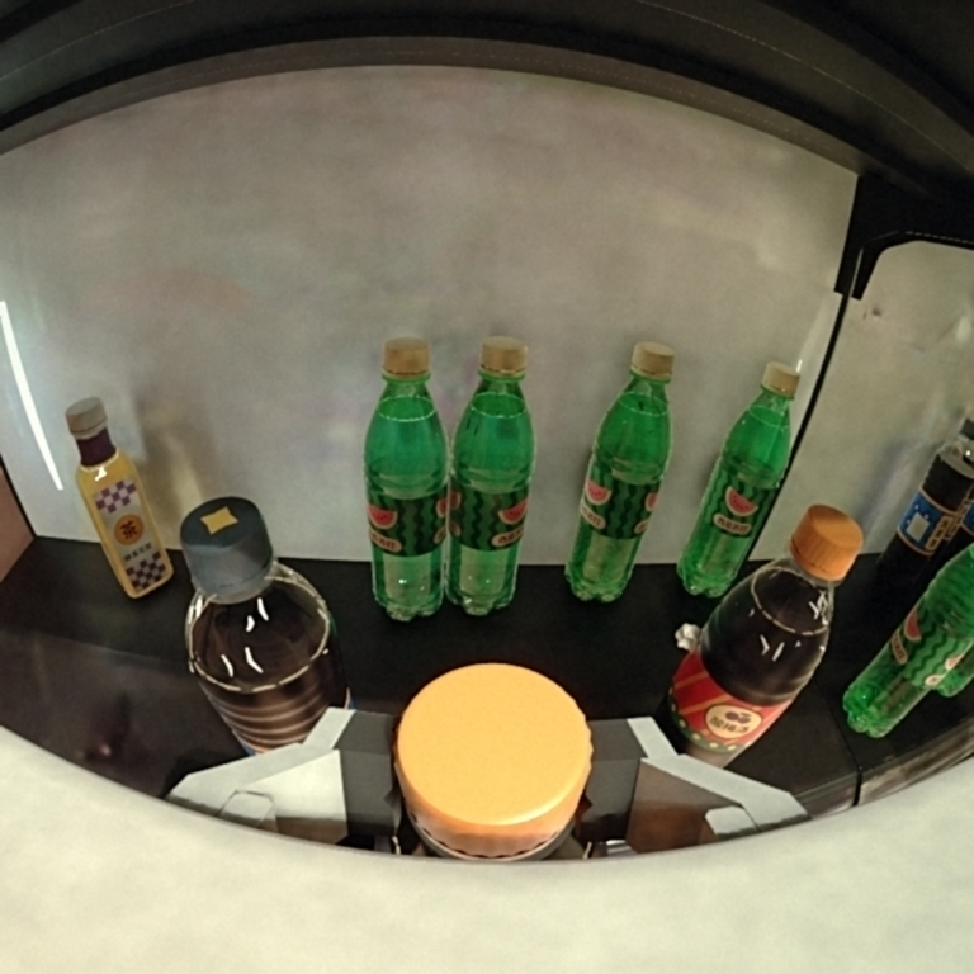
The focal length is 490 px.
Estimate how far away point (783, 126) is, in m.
0.197
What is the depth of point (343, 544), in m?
0.455
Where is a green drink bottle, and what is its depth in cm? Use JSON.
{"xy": [939, 636], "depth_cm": 23.9}
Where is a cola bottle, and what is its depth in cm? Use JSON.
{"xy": [731, 648], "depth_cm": 19.8}
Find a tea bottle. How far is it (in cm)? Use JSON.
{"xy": [129, 507], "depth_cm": 34.5}
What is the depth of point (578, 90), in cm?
25.0
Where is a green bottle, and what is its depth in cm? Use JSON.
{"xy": [628, 463], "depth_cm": 35.1}
